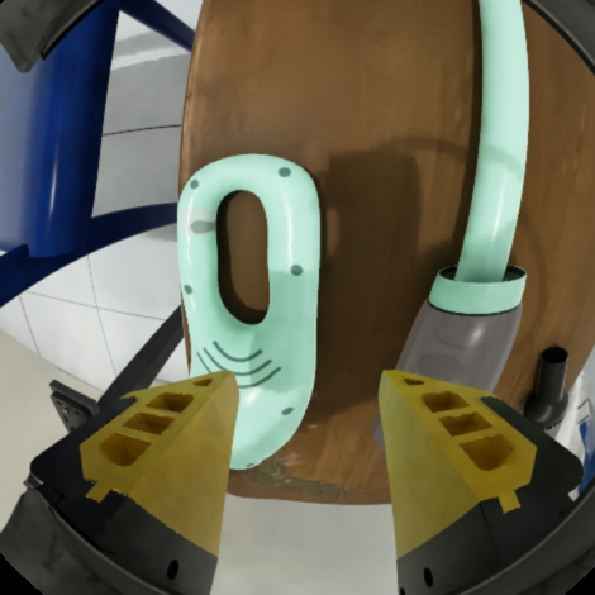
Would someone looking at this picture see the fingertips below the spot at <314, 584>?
No.

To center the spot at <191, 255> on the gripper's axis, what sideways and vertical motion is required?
To center the spot at <191, 255> on the tool axis, the gripper moves 7.0cm left and 1.7cm up.

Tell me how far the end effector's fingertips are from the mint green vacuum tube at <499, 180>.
The mint green vacuum tube sits 14.5cm from the gripper's fingertips.

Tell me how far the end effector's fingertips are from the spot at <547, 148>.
The spot at <547, 148> sits 24.8cm from the gripper's fingertips.

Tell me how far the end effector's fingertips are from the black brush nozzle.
The black brush nozzle sits 30.3cm from the gripper's fingertips.

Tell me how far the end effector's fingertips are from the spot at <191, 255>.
The spot at <191, 255> sits 10.6cm from the gripper's fingertips.

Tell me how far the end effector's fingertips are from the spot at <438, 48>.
The spot at <438, 48> sits 22.0cm from the gripper's fingertips.

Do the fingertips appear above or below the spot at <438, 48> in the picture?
The fingertips appear below the spot at <438, 48> in the picture.

